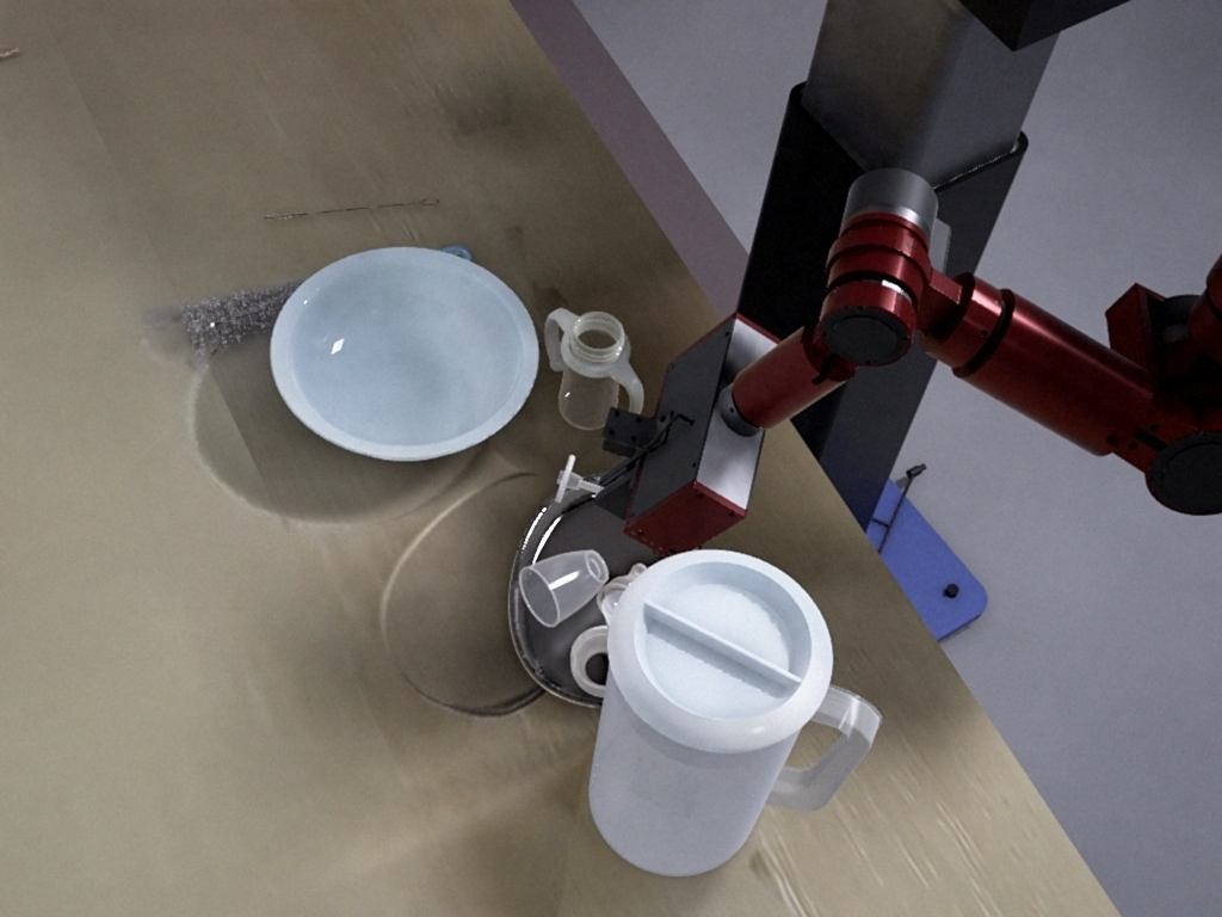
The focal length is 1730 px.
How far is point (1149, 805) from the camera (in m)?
2.067
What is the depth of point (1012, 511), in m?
2.287
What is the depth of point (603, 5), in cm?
276.1
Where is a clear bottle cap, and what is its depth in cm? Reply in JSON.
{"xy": [559, 574], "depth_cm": 124.3}
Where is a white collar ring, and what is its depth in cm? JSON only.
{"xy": [585, 650], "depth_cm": 125.9}
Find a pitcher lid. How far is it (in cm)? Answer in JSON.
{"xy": [729, 637], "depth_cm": 104.5}
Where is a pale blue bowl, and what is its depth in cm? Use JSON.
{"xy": [399, 392], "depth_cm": 136.8}
